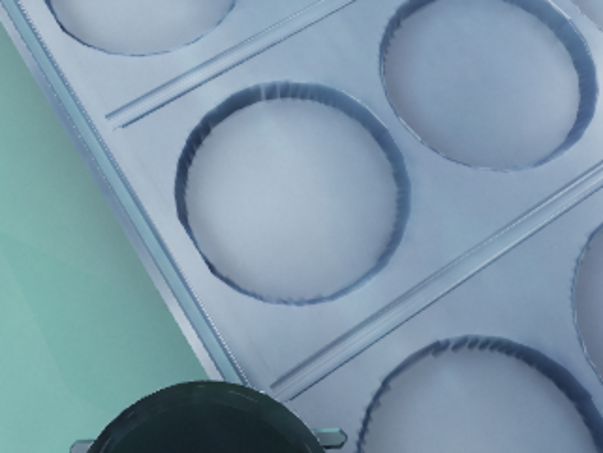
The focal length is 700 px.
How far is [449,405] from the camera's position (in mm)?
148

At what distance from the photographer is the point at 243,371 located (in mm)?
140

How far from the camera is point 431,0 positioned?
17.3 cm

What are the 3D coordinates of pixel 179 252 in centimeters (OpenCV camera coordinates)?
(-2.6, 0.5, 14.5)

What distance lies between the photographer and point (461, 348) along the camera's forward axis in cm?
15.1

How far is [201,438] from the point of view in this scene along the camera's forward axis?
0.112m

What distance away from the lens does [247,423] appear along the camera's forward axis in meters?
0.113

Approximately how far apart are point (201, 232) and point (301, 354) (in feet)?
0.112

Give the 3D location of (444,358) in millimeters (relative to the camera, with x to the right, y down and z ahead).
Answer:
(29, 27, 150)

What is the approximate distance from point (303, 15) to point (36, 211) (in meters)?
0.106

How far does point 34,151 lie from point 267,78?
9.7cm

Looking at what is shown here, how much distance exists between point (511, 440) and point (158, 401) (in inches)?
2.91

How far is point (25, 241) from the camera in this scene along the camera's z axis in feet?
0.687

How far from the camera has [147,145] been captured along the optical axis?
5.95 inches

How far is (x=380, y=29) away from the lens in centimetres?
16.4

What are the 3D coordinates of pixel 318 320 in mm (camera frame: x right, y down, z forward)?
(3, 19, 144)
